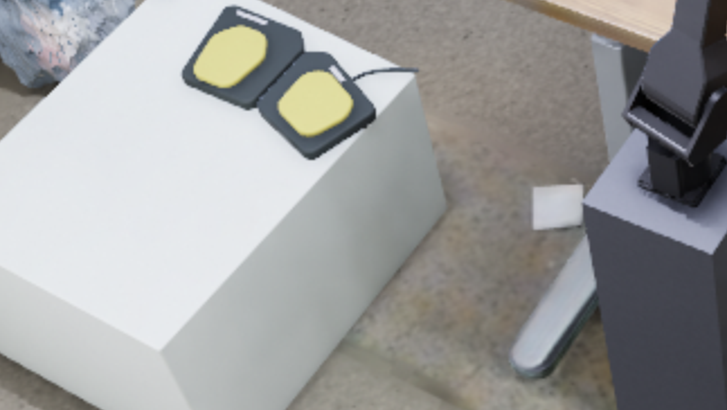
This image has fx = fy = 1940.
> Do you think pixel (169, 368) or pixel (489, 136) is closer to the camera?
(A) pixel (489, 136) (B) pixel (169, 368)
(B) pixel (169, 368)
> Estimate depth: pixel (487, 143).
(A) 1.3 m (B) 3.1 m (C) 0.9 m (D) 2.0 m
(B) 3.1 m
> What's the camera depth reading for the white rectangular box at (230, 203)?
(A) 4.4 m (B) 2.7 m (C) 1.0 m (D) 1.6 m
(B) 2.7 m
